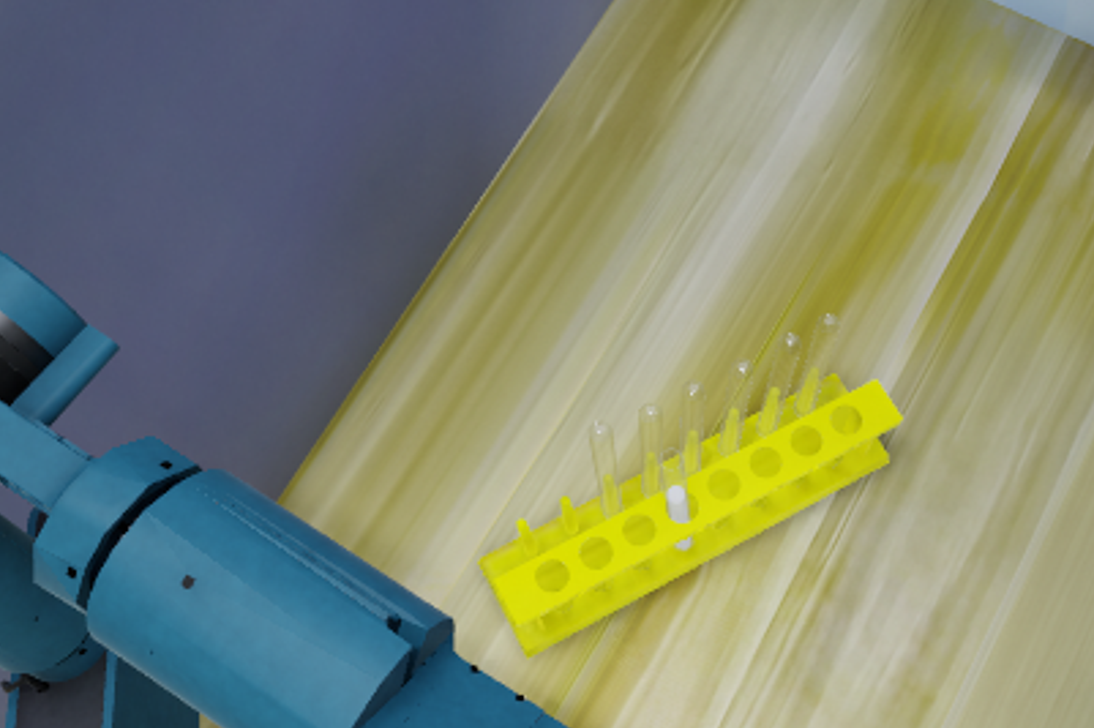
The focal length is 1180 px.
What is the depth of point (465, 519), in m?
0.865
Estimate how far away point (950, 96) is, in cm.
98.7
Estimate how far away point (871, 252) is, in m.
0.938
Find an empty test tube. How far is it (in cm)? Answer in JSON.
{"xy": [806, 393], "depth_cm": 83.2}
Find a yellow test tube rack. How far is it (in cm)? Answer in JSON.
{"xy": [836, 453], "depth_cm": 78.8}
